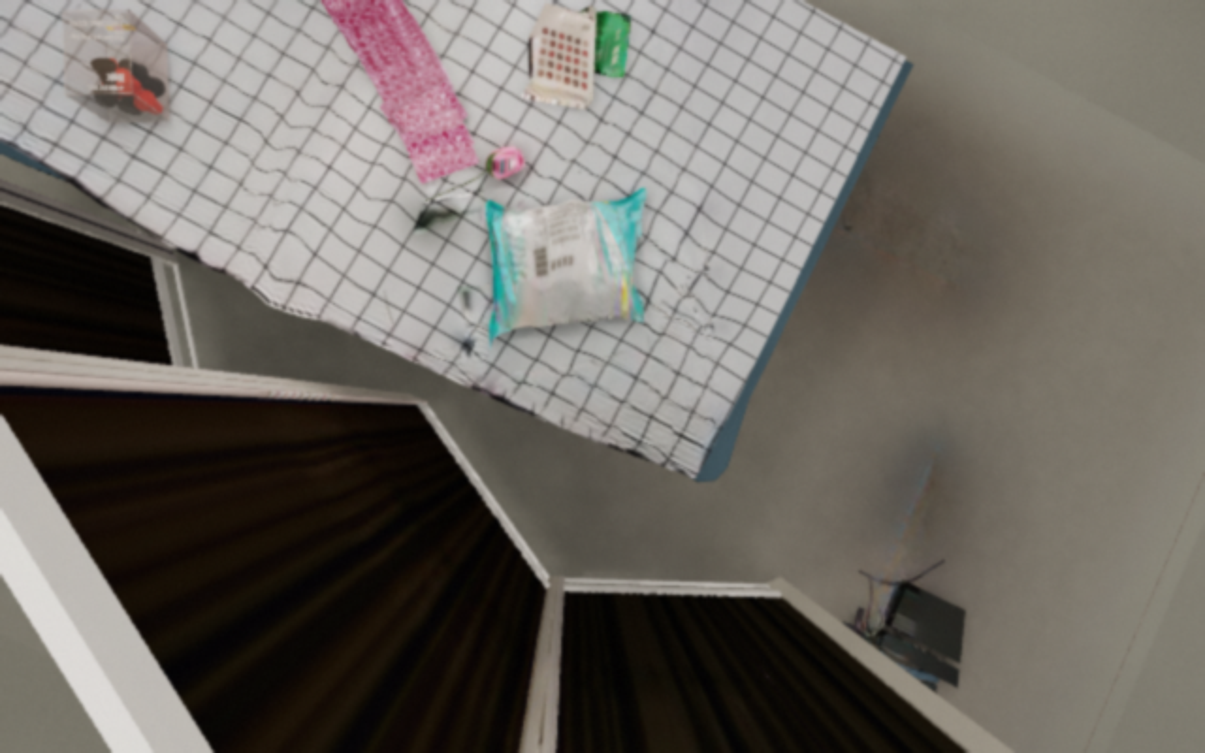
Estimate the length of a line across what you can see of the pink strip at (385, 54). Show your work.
Real size ≈ 9.8 cm
Endpoints: (363, 67), (423, 33)
Size in the image = √((423 - 363)² + (67 - 33)²) = 69 px
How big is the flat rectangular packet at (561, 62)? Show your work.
Real size ≈ 14.3 cm
Endpoints: (556, 105), (568, 9)
Size in the image = √((568 - 556)² + (105 - 9)²) = 97 px
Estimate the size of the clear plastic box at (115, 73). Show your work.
Real size ≈ 14.0 cm
Endpoints: (114, 9), (117, 122)
Size in the image = √((117 - 114)² + (122 - 9)²) = 113 px
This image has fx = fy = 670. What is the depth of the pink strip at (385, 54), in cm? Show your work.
Depth = focal length · real size / size in the image = 670 · 9.8 / 69 = 95.2 cm
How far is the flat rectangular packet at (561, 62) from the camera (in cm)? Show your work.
Depth = focal length · real size / size in the image = 670 · 14.3 / 97 = 98.8 cm
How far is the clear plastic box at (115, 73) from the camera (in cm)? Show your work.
Depth = focal length · real size / size in the image = 670 · 14.0 / 113 = 83.0 cm
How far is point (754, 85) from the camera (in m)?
0.992
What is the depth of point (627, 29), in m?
0.980
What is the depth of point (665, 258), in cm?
97.0
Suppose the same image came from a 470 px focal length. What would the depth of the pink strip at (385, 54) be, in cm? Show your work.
Depth = focal length · real size / size in the image = 470 · 9.8 / 69 = 66.8 cm
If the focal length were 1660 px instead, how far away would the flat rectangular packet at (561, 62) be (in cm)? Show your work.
Depth = focal length · real size / size in the image = 1660 · 14.3 / 97 = 244.7 cm
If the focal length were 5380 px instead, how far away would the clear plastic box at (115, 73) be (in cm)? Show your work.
Depth = focal length · real size / size in the image = 5380 · 14.0 / 113 = 666.5 cm
